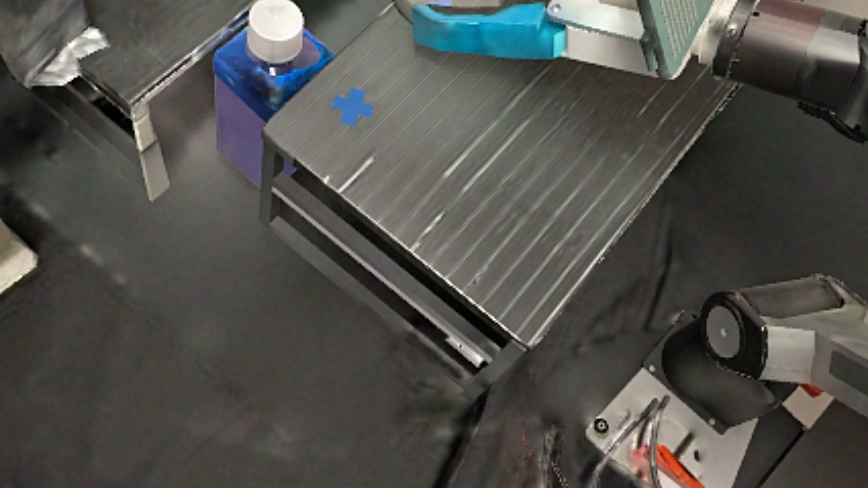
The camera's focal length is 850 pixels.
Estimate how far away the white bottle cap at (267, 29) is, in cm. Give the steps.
Real size ≈ 3.8 cm
Opposite edges: (247, 29), (301, 29)
Size in pixels = 301 - 247 = 54 px
Distance from the camera = focal length × real size / size in pixels = 850 × 3.8 / 54 = 59.8 cm
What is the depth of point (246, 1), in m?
0.648
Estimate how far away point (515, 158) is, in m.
0.636
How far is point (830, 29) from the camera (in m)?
0.512
